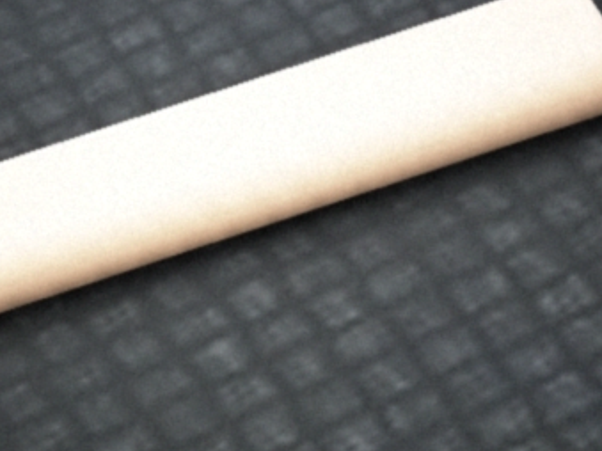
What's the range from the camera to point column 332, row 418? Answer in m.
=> approximately 0.495 m
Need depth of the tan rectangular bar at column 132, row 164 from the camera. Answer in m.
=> approximately 0.523 m
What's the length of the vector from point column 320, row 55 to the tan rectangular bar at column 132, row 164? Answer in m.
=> approximately 0.044 m
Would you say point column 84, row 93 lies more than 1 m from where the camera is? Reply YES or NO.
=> NO
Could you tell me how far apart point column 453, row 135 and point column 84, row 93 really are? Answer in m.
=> approximately 0.062 m
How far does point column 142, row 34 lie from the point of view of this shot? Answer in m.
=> approximately 0.569 m
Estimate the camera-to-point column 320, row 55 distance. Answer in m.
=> approximately 0.556 m
